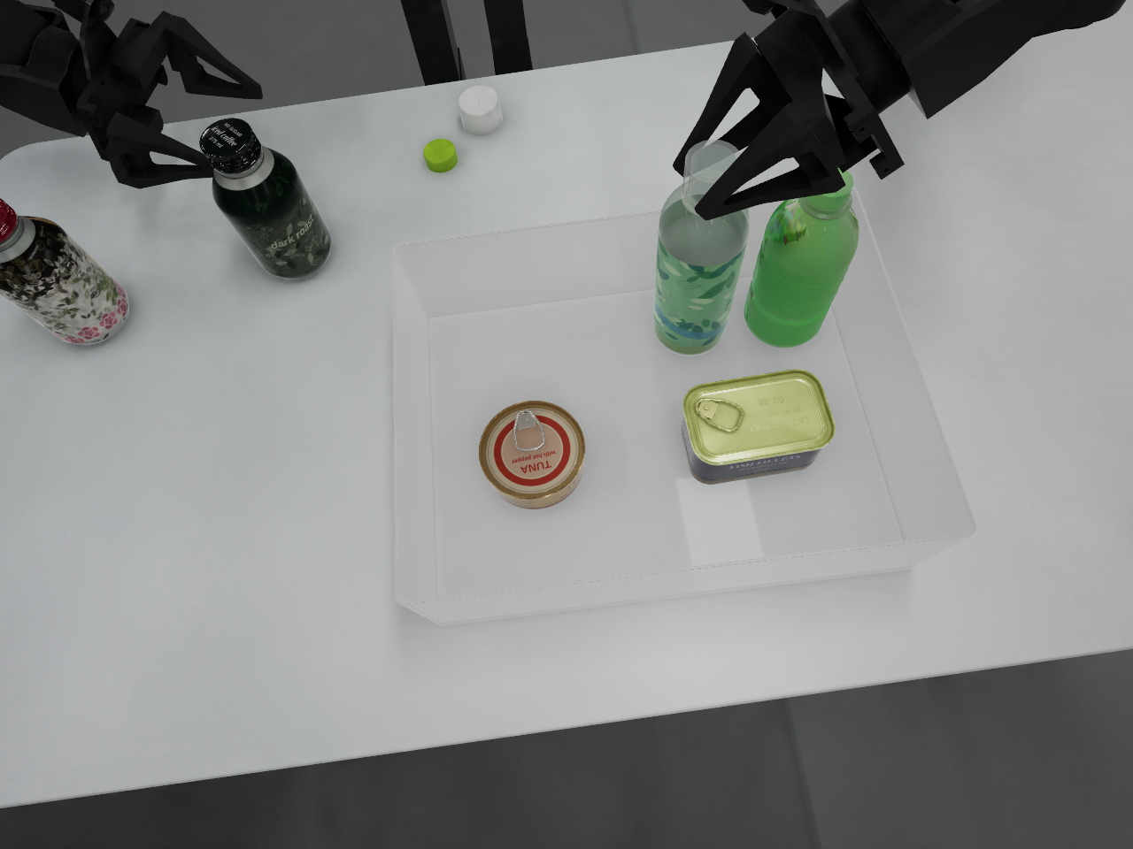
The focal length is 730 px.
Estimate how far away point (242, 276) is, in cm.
64.0
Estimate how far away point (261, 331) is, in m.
0.615
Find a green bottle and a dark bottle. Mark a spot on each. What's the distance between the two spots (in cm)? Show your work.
Green bottle: pixel (782, 315), depth ≈ 52.9 cm
Dark bottle: pixel (270, 213), depth ≈ 55.7 cm
Gap in the image plane ≈ 38.9 cm
Depth gap = 55.7 - 52.9 = 2.8 cm
Distance = √(gap in the image plane² + depth gap²) = √(38.9² + 2.8²) = 39.0 cm
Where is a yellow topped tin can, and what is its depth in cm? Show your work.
Location: (789, 412)
Edge pixels: (681, 438), (831, 413)
Apparent span = √((831 - 681)² + (438 - 413)²) = 152 px
Physical span ≈ 10.3 cm
Depth = focal length × physical span / apparent span = 730 × 10.3 / 152 = 49.5 cm
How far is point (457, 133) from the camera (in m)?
0.694
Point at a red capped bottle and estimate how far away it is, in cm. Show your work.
Location: (51, 272)
Edge pixels: (3, 240), (120, 328)
Apparent span = √((120 - 3)² + (328 - 240)²) = 146 px
Physical span ≈ 10.9 cm
Depth = focal length × physical span / apparent span = 730 × 10.9 / 146 = 54.5 cm
